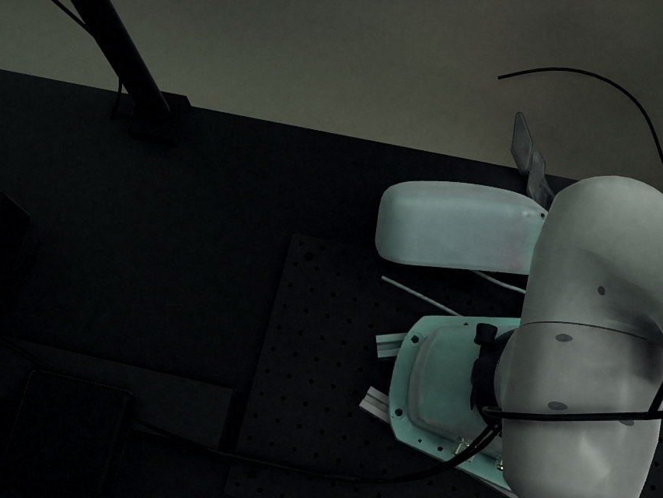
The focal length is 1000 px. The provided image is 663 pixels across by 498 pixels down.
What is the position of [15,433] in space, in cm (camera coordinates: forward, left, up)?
(109.7, 34.6, -20.1)

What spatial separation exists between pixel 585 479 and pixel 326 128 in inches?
60.71

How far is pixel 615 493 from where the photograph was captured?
66.6 cm

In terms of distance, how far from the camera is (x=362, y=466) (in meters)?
1.089

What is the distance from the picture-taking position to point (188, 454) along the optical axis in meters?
1.116

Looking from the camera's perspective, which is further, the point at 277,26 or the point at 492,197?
the point at 277,26

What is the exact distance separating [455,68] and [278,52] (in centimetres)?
38.7

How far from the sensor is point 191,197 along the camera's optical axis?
1.202 m

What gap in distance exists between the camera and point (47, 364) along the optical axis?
1139 mm

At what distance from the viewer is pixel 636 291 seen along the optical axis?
0.648m

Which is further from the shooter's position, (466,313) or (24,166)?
(24,166)

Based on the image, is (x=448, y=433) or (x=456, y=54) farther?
(x=456, y=54)

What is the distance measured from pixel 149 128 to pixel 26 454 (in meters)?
0.402

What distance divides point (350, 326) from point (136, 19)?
134.9 cm

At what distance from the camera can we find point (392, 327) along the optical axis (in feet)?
3.696

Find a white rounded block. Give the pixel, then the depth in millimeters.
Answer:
(427,207), 1049 millimeters

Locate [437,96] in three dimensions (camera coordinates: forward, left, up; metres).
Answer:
(2.140, -0.226, 0.325)

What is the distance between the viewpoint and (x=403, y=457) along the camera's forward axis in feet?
3.563
